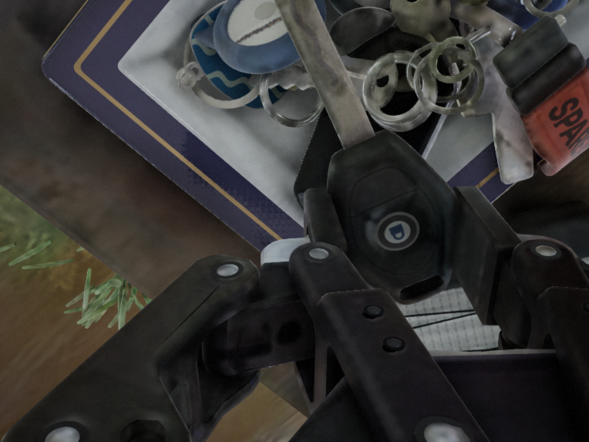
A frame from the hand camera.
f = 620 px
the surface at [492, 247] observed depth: 13.9 cm
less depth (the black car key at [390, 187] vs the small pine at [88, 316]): the black car key
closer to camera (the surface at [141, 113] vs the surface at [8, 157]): the surface at [141, 113]
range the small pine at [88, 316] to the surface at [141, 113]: 49.7 cm
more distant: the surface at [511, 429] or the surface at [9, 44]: the surface at [9, 44]
